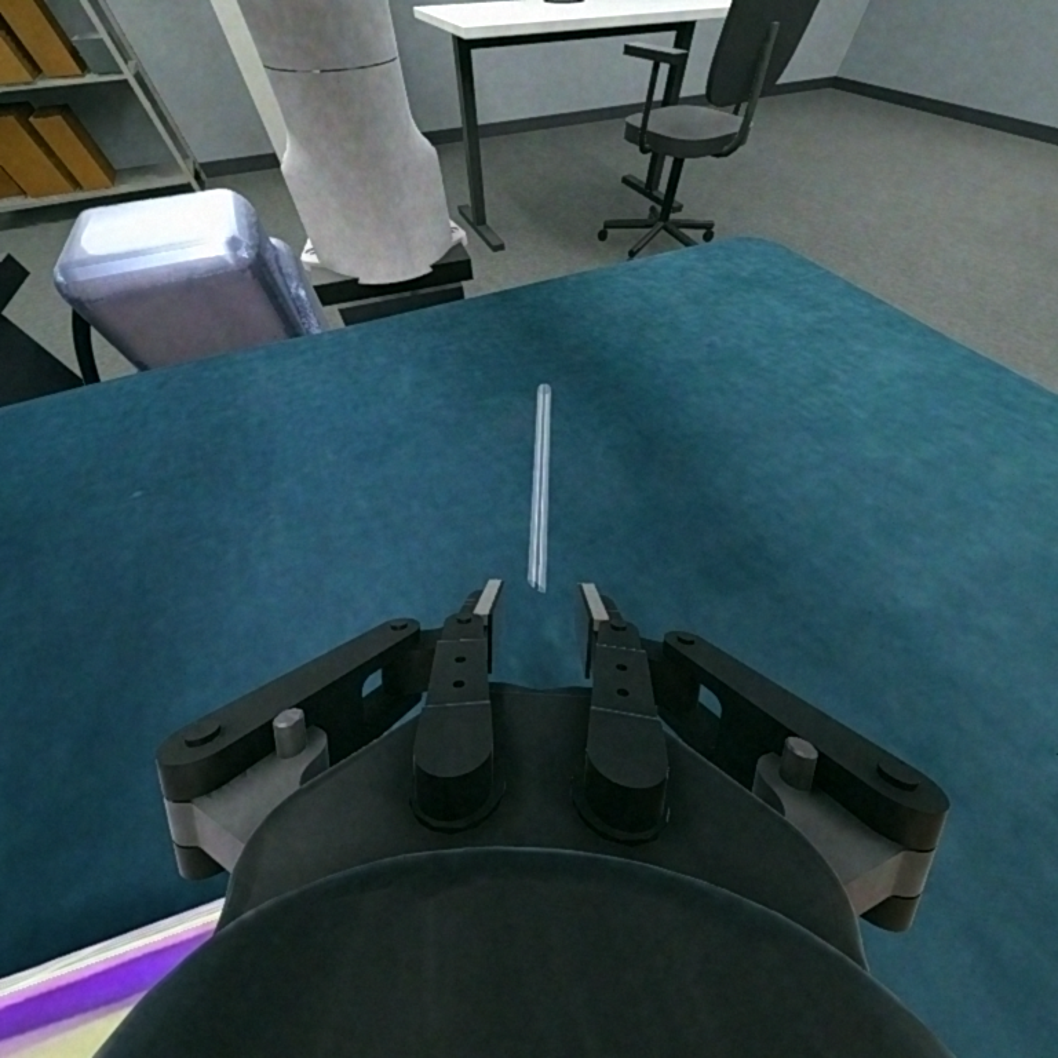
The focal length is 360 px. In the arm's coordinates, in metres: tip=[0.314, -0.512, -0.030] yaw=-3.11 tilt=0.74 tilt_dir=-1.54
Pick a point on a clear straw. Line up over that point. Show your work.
Clear straw: at (540, 481)
Where the gripper would land: (538, 644)
Offset right in the picture ≈ -0.003 m
Offset up in the picture ≈ 0.109 m
Picture right, in the arm's axes = (cos(yaw), sin(yaw)) = (cos(-3.11), sin(-3.11)) = (-1.000, -0.032)
Picture up, in the arm's axes = (-sin(yaw), cos(yaw)) = (0.032, -1.000)
Move = offset right × picture right + offset up × picture up = -0.003 × (-1.000, -0.032) + 0.109 × (0.032, -1.000) = (0.006, -0.109) m
Target = tip + move = (0.314, -0.512) + (0.006, -0.109) = (0.320, -0.621) m
Length of the move = √(0.006² + (-0.109)²) = 0.109 m
Lined up to begin with (within 0.02 m)? 0.109 ≥ 0.02, so no
